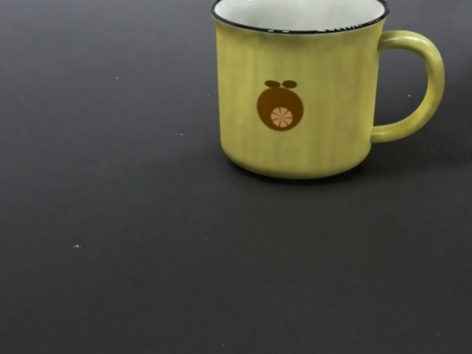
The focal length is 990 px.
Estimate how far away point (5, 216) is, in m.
0.508
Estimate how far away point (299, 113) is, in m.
0.511
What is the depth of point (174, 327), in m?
0.410
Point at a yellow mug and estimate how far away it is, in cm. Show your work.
Position in the image: (318, 85)
Edge pixels: (218, 88), (444, 70)
Span in pixels = sqrt((444 - 218)^2 + (88 - 70)^2) = 227 px
Actual span: about 11.9 cm
Distance from the camera = focal length * actual span / span in pixels = 990 * 11.9 / 227 = 51.9 cm
